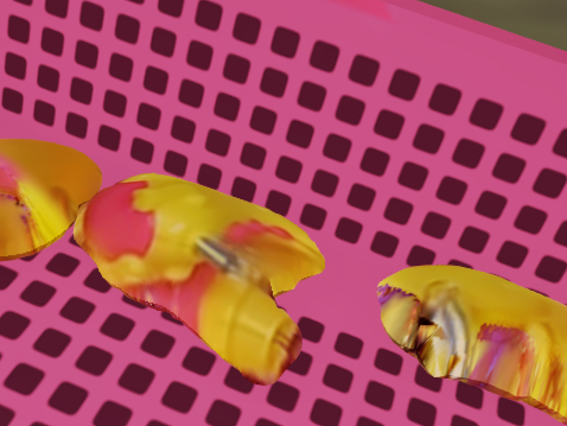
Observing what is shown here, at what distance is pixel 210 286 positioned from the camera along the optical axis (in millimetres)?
185

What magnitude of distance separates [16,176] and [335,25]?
0.340ft

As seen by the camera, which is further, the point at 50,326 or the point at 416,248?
the point at 416,248

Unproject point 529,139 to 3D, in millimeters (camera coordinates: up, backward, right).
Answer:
(22, -202, 74)

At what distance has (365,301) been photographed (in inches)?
8.79

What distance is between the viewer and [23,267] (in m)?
0.205

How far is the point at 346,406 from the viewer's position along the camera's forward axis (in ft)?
0.632

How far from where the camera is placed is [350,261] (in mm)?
233

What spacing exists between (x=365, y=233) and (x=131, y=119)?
3.56 inches

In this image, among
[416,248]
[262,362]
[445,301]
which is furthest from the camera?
[416,248]

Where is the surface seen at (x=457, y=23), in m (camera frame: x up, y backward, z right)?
(0.056, -0.199, 0.051)

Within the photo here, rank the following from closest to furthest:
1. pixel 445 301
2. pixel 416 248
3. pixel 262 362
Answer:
pixel 262 362, pixel 445 301, pixel 416 248

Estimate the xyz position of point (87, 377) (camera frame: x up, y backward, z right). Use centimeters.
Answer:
(-4.5, -18.3, -5.3)

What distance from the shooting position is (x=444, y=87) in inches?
7.96

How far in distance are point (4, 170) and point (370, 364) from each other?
0.401ft

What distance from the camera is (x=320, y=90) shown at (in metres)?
0.213

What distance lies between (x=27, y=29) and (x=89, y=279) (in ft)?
0.299

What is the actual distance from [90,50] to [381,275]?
0.410 feet

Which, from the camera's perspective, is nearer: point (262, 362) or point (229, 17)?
point (262, 362)

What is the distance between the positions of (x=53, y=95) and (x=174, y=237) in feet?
0.278

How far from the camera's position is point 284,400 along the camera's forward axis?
7.47 inches

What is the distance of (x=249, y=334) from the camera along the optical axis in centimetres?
18.0
